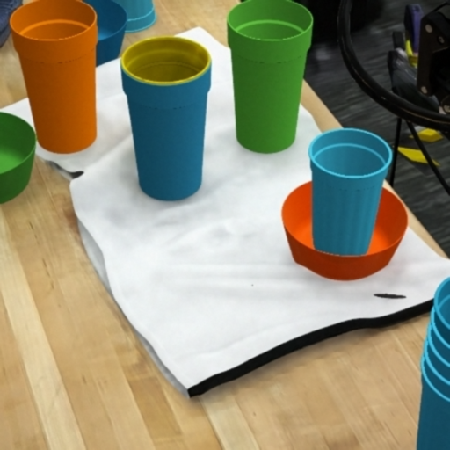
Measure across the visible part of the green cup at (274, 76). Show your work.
Real size: about 7.4 cm
Edge pixels: (233, 76), (303, 76)
Size in pixels = 303 - 233 = 70 px
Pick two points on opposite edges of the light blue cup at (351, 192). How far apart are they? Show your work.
Real size: about 6.3 cm
Edge pixels: (312, 192), (381, 192)
Size in pixels = 381 - 312 = 69 px
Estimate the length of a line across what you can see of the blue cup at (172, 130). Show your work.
Real size: about 7.3 cm
Edge pixels: (131, 130), (204, 130)
Size in pixels = 204 - 131 = 73 px
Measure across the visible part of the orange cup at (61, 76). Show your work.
Real size: about 7.5 cm
Edge pixels: (23, 76), (95, 76)
Size in pixels = 95 - 23 = 72 px
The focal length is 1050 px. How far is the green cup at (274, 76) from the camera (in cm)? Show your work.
Distance = focal length * real size / size in pixels = 1050 * 7.4 / 70 = 111.0 cm
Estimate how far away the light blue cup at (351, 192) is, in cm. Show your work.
Distance = focal length * real size / size in pixels = 1050 * 6.3 / 69 = 95.9 cm
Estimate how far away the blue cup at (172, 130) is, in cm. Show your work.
Distance = focal length * real size / size in pixels = 1050 * 7.3 / 73 = 105.0 cm
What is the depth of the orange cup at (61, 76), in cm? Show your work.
Distance = focal length * real size / size in pixels = 1050 * 7.5 / 72 = 109.4 cm
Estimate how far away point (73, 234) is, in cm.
104.9
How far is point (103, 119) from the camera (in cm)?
119.0
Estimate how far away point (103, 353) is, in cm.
92.7
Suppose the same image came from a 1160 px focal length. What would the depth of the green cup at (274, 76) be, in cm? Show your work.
Distance = focal length * real size / size in pixels = 1160 * 7.4 / 70 = 122.6 cm
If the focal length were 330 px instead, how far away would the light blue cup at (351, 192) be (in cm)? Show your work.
Distance = focal length * real size / size in pixels = 330 * 6.3 / 69 = 30.1 cm
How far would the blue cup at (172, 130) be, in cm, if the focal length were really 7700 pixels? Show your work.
Distance = focal length * real size / size in pixels = 7700 * 7.3 / 73 = 770.0 cm
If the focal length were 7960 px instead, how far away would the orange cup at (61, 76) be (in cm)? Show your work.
Distance = focal length * real size / size in pixels = 7960 * 7.5 / 72 = 829.2 cm
